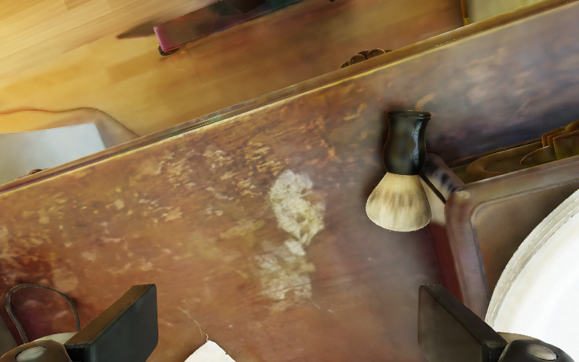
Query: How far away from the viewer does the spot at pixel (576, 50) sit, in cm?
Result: About 28.2 cm
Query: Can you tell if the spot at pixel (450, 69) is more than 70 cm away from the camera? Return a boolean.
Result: False
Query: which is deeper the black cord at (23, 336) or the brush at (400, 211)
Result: The black cord
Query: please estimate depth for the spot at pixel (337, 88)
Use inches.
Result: About 12.3 in
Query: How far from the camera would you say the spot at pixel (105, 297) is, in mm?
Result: About 411 mm
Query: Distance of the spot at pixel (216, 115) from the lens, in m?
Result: About 0.338 m
